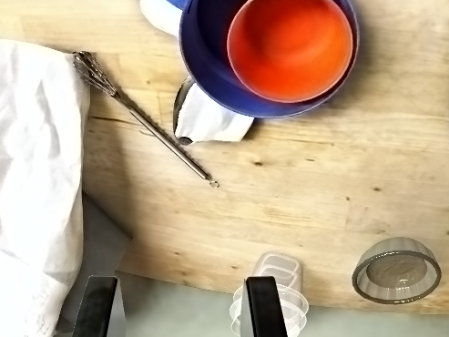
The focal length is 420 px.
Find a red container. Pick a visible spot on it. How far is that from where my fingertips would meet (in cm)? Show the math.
Where the fingertips would meet: pixel (182, 301), depth ≈ 10.2 cm
Red container: pixel (280, 58), depth ≈ 28.7 cm
Ahead = object depth - fingertip depth = 28.7 - 10.2 = 18.5 cm
Right of the fingertips ≈ 6.1 cm
Down from the fingertips ≈ -8.7 cm
Total distance = √(ahead² + right² + down²) = √(18.5² + 6.1² + (-8.7)²) = 21.3 cm
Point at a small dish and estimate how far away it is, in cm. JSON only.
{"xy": [412, 276], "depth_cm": 36.7}
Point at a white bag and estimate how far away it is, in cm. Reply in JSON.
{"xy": [26, 204], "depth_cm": 33.5}
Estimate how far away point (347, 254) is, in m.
0.39
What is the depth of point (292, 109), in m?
0.27
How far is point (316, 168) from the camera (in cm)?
34.4
